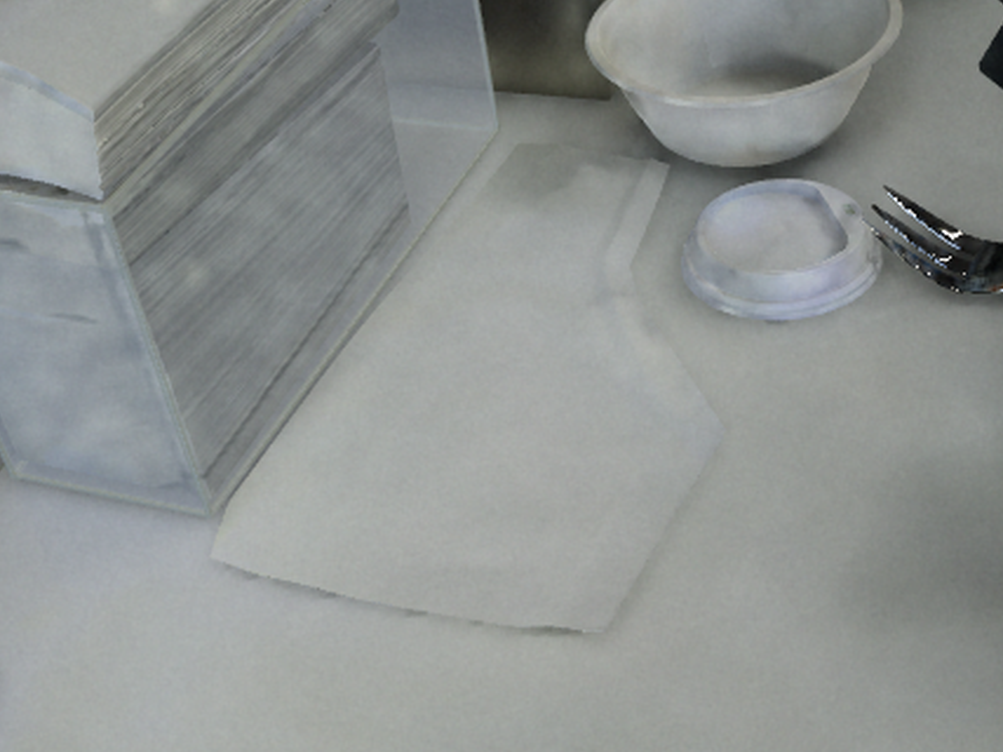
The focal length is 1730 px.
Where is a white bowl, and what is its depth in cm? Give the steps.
Location: (703, 19)
Edge pixels: (590, 57), (880, 57)
Apparent size = 880 - 590 = 290 px
Real size: about 13.9 cm
Depth = focal length * real size / apparent size = 1730 * 13.9 / 290 = 82.9 cm
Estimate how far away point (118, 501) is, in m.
0.729
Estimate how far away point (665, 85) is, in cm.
91.1
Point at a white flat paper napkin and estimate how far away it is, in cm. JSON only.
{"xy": [503, 494], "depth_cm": 69.8}
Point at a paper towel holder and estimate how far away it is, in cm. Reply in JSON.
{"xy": [64, 351], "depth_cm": 67.7}
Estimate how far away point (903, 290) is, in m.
0.769
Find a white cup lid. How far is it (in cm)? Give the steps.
Location: (811, 257)
Edge pixels: (684, 249), (880, 249)
Apparent size = 880 - 684 = 196 px
Real size: about 8.9 cm
Depth = focal length * real size / apparent size = 1730 * 8.9 / 196 = 78.6 cm
